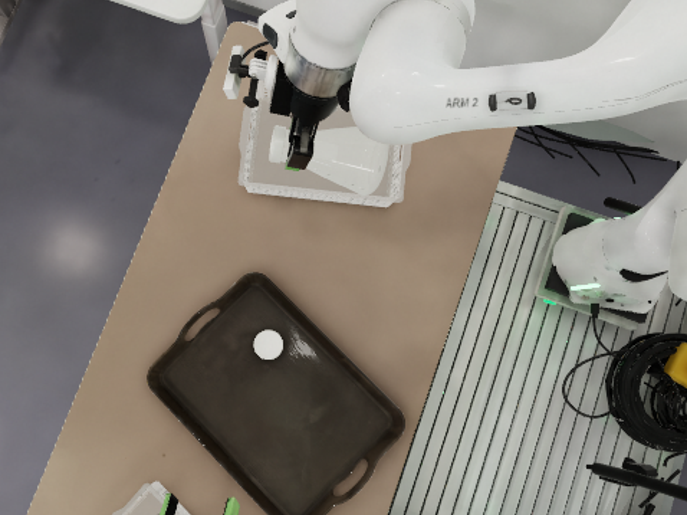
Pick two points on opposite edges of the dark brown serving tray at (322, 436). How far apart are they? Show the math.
Physical size ≈ 29.0 cm
Edge pixels: (217, 461), (334, 344)
Apparent size = √((334 − 217)² + (461 − 344)²) = 165 px
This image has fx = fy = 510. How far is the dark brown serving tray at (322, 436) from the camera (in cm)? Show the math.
Depth = focal length × physical size ÷ apparent size = 510 × 29.0 ÷ 165 = 89.6 cm
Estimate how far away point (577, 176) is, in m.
1.878
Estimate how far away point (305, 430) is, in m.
0.906
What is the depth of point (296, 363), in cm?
92.1
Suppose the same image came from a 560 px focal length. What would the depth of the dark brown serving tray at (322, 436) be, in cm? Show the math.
Depth = focal length × physical size ÷ apparent size = 560 × 29.0 ÷ 165 = 98.4 cm
